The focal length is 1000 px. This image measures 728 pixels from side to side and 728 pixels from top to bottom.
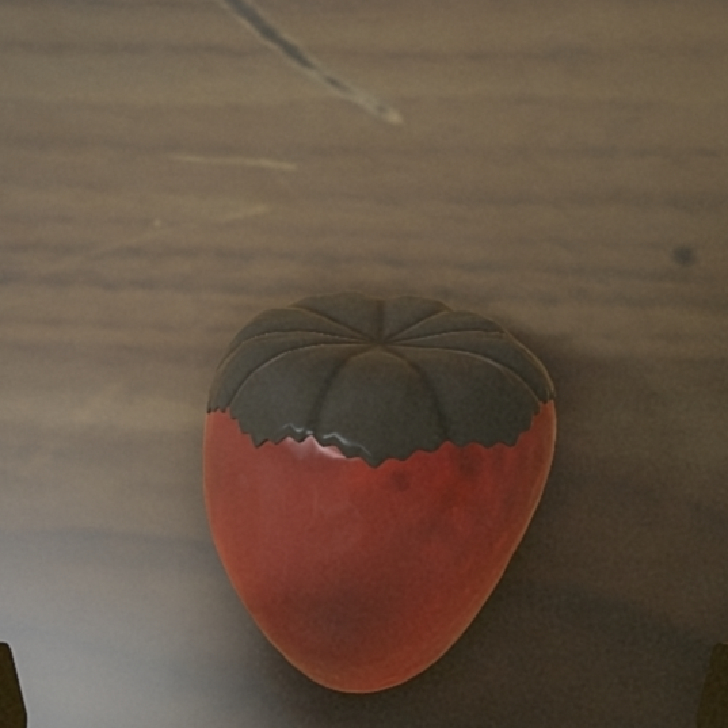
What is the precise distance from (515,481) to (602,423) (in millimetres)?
39

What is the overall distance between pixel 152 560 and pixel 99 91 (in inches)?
2.76

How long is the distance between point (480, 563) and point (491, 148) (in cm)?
6.9

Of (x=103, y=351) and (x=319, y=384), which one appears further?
(x=103, y=351)

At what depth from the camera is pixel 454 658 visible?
13.1cm

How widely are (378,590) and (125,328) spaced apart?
6.1 centimetres

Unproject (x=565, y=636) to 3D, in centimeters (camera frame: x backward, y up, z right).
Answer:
(-13.2, -3.6, 2.7)

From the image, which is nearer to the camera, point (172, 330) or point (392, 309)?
point (392, 309)

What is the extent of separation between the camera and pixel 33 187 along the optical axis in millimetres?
147

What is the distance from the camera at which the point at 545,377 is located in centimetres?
11.1

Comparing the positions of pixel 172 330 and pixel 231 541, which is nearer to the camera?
pixel 231 541

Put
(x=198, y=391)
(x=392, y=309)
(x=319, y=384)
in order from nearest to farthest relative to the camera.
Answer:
(x=319, y=384) < (x=392, y=309) < (x=198, y=391)

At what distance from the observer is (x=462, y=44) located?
152 millimetres

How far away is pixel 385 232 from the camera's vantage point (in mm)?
145

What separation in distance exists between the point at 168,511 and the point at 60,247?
4.2cm

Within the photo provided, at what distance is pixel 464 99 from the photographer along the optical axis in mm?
150

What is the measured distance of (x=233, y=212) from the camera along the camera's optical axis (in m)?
0.146

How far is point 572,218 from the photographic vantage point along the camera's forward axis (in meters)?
0.146

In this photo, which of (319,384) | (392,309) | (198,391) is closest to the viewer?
(319,384)

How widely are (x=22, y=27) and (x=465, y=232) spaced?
75mm

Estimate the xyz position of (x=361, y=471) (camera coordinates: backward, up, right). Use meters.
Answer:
(-0.096, -0.010, 0.000)

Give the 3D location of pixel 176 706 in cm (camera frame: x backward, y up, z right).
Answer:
(-13.0, -4.5, -2.4)

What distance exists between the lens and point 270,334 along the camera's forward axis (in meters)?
0.109
